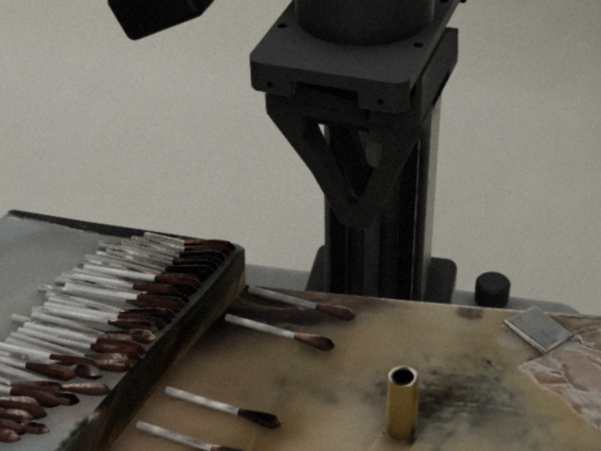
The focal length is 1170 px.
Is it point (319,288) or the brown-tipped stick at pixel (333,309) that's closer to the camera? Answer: the brown-tipped stick at pixel (333,309)
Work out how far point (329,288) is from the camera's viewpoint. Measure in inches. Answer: 48.6 inches
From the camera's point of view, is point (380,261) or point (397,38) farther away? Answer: point (380,261)
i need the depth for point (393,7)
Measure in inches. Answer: 17.8 inches
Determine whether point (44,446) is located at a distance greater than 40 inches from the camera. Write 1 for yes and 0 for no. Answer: 0
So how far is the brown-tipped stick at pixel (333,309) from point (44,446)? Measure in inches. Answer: 6.4 inches
